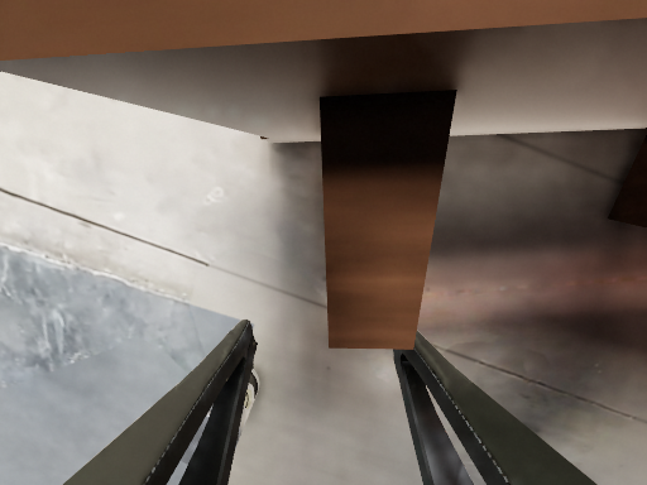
**Question:** Estimate the distance between the camera and the spot at pixel (x=446, y=365). Tell me briefly.
**Answer:** The depth of the spot at pixel (x=446, y=365) is 2.6 inches.

**Question:** Distance of the spot at pixel (x=206, y=428) from the lens? Answer in a sentence.
**Answer:** From the lens, the spot at pixel (x=206, y=428) is about 2.9 inches away.

**Question:** Compute the depth of the spot at pixel (x=411, y=393) in camera coordinates. Answer in a sentence.
**Answer:** The spot at pixel (x=411, y=393) is at a depth of 3.2 inches.

**Question:** Estimate the camera's range to the spot at pixel (x=365, y=337). Tell me briefly.
**Answer:** The depth of the spot at pixel (x=365, y=337) is 2.5 inches.

**Question:** Checking: how far is the spot at pixel (x=420, y=101) from my camera right now? Answer in a sentence.
**Answer:** The camera is separated from the spot at pixel (x=420, y=101) by 1.6 inches.

**Question:** Note to self: check how much farther the spot at pixel (x=434, y=350) is from the camera than the spot at pixel (x=106, y=25). Answer in a sentence.
**Answer:** The depth of the spot at pixel (x=434, y=350) minus the depth of the spot at pixel (x=106, y=25) comes out to 2.1 inches.

**Question:** dist the spot at pixel (x=420, y=101) to the spot at pixel (x=206, y=428)? Reply in plain English.
**Answer:** Straight-line distance, the spot at pixel (x=420, y=101) to the spot at pixel (x=206, y=428): 4.5 inches.

